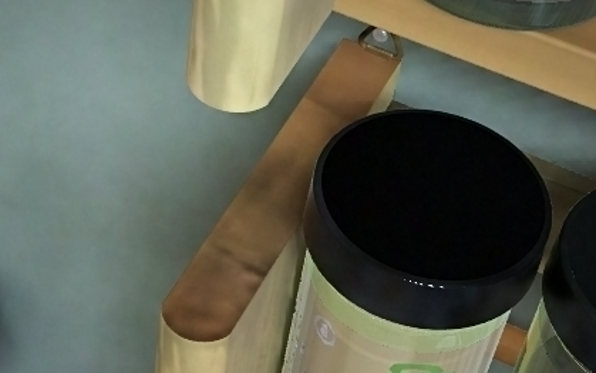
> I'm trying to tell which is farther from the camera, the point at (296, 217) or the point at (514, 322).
the point at (514, 322)
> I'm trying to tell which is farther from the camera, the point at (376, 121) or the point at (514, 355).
the point at (514, 355)
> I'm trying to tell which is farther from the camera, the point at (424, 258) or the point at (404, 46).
the point at (404, 46)
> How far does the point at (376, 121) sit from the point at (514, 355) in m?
0.089 metres
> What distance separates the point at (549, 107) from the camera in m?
0.335 metres, roughly.
